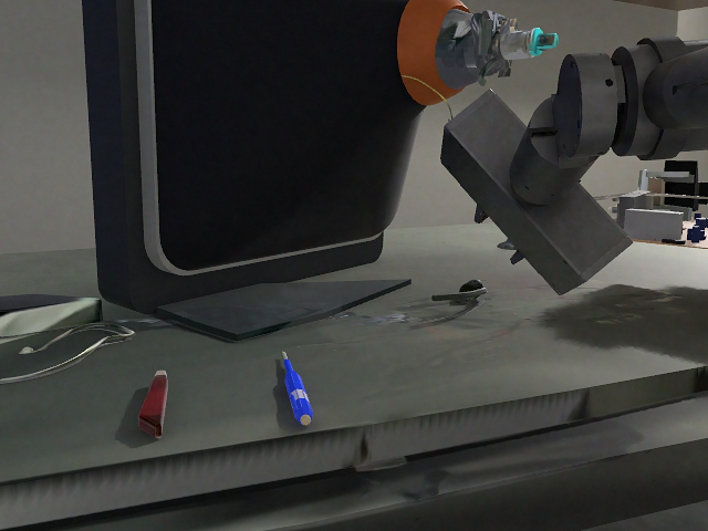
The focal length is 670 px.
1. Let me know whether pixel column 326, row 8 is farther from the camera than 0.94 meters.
No.
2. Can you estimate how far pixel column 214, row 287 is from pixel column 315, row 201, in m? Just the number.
0.181
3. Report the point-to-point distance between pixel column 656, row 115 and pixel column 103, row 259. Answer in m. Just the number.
0.678
